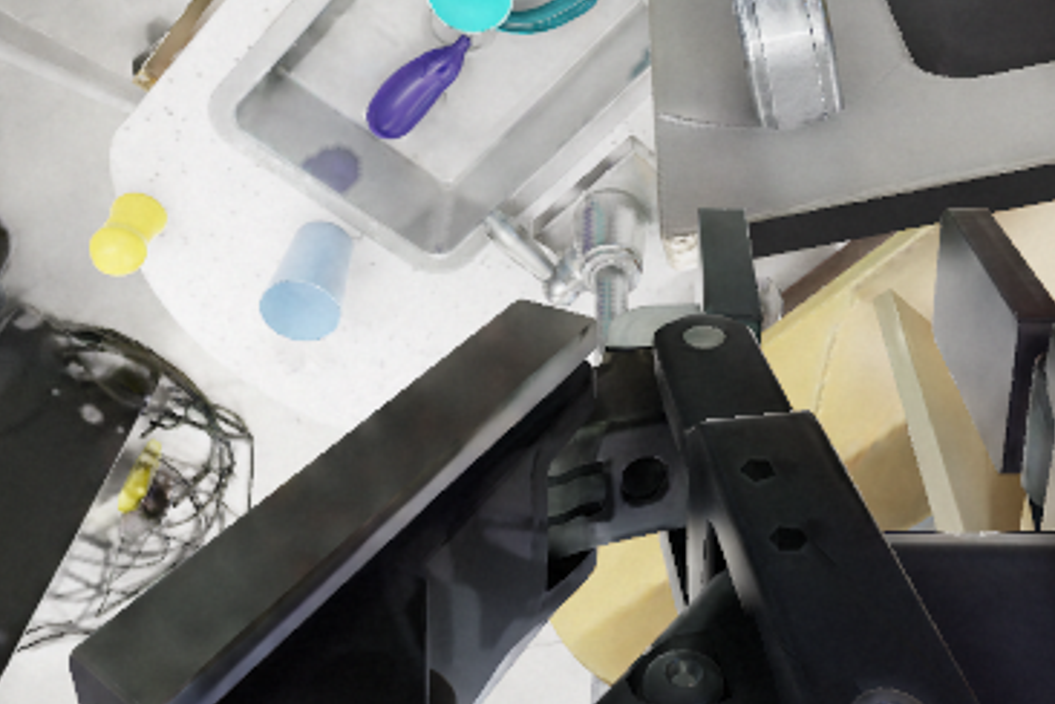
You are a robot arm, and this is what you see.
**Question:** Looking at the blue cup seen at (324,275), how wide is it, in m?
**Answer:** Roughly 0.043m.

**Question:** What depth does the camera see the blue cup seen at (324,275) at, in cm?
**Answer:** Depth: 66.8cm.

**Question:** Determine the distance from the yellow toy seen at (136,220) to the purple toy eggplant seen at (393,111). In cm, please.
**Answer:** Estimated: 16.5cm.

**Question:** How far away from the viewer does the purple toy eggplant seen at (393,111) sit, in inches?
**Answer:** About 27.9in.

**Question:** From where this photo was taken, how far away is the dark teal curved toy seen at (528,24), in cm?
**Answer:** Around 69.4cm.

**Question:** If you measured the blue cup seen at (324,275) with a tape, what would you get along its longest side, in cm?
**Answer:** Around 7.4cm long.

